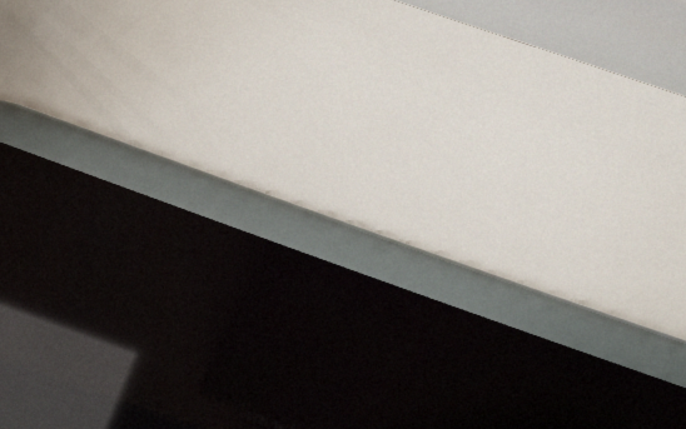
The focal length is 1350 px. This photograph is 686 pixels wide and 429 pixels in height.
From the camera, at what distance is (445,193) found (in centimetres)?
20.3

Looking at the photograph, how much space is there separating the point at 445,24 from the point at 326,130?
0.03m

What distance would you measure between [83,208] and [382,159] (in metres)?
0.04

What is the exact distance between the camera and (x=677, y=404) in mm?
189

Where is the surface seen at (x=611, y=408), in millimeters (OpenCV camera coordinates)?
(38, 28, 190)

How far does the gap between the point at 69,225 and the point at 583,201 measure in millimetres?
76

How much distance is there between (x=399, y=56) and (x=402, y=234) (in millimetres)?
28

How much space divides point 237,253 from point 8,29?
0.05m

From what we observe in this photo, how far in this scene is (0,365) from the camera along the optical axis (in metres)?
0.20

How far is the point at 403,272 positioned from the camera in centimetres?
19.6

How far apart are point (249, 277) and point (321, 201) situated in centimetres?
1.6

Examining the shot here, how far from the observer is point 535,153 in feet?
0.67

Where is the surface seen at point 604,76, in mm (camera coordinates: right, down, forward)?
(40, -21, 205)

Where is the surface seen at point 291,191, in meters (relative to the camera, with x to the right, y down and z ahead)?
(-0.008, -0.003, 0.205)

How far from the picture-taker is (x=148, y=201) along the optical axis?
203mm

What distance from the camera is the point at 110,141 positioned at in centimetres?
20.6

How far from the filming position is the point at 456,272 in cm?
19.6

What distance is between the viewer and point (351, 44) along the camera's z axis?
0.21m
